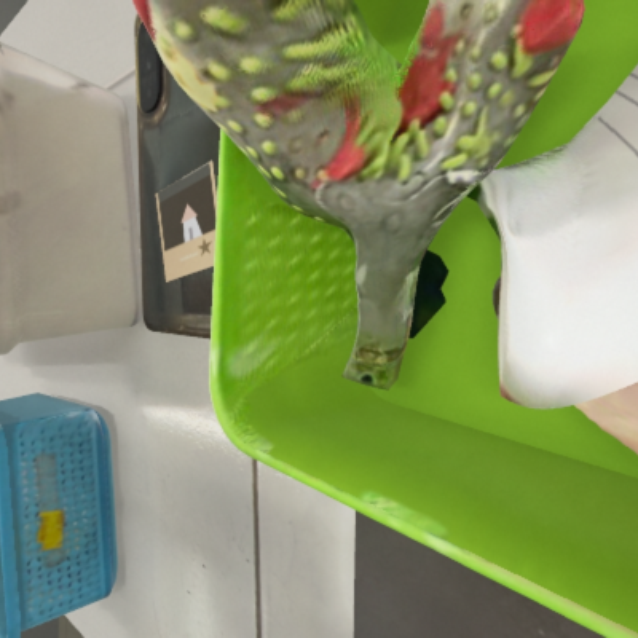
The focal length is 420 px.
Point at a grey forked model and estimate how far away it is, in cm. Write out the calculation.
Pixel: (364, 112)
Edges: (358, 6), (358, 382)
Span in pixels = 382 − 6 = 376 px
True span ≈ 8.8 cm
Depth = focal length × true span / span in pixels = 420 × 8.8 / 376 = 9.8 cm
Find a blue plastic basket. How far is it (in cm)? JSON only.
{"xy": [2, 484], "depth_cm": 25.0}
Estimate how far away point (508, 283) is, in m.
0.095
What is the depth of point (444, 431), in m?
0.118
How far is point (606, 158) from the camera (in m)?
0.092
